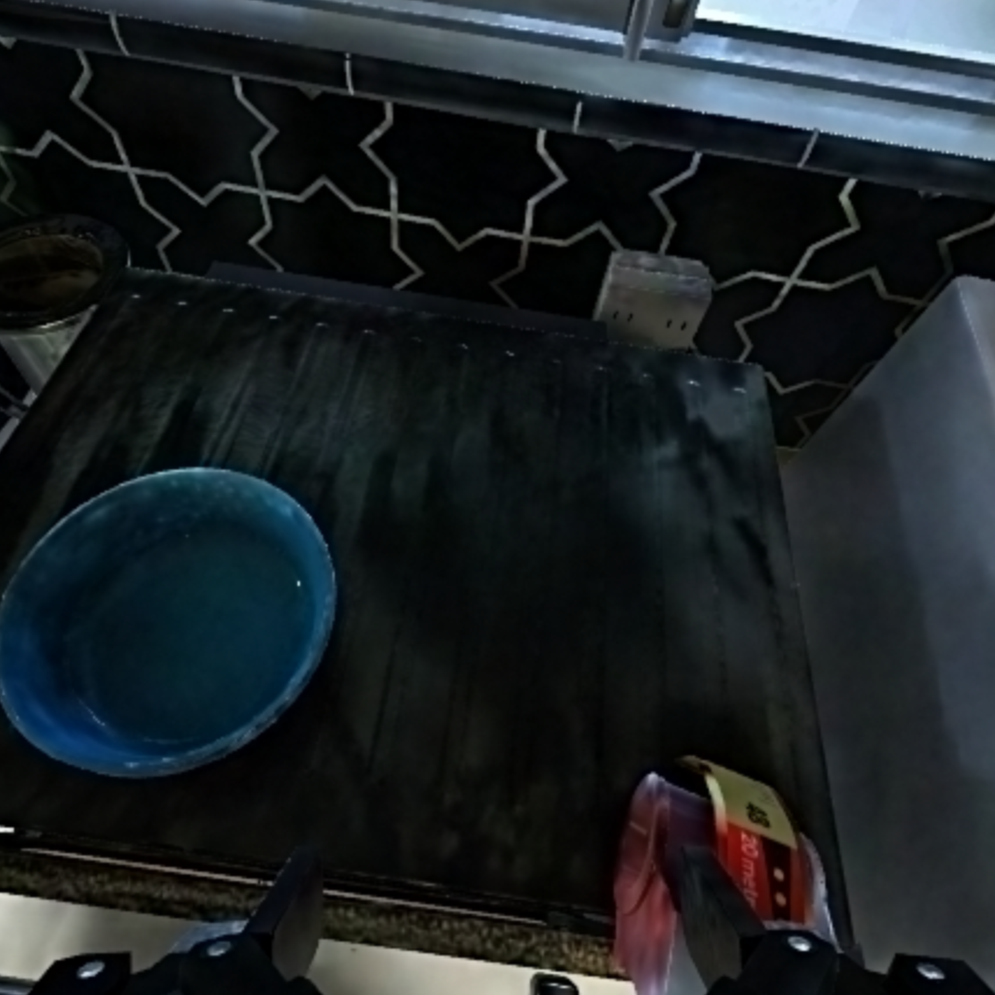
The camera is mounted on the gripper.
how far ahead along the gripper direction is the blue bowl at x=91, y=668
[inches] Roughly is fine. Answer in JSON. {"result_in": 3}
Sideways move to line up with the blue bowl at x=91, y=668, please. [inches] Roughly is fine. Answer in JSON. Count right as positive. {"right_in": -6}
Relative to my gripper, is the surface at x=103, y=782 on the left or the right? Answer in JSON. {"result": "left"}
To line the hand up with the surface at x=528, y=898, how far left or right, and how far up or down, in inches? Roughly is fine. Answer in JSON. Count right and down as positive. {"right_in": 0, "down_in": 2}
What distance along the pointing axis separates the jaws from the surface at x=103, y=782, in inches? Roughly is fine. Answer in JSON. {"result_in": 3}
Tell me how much farther the gripper must advance to line up with the surface at x=528, y=898. [inches] Roughly is fine. Answer in JSON. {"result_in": 3}
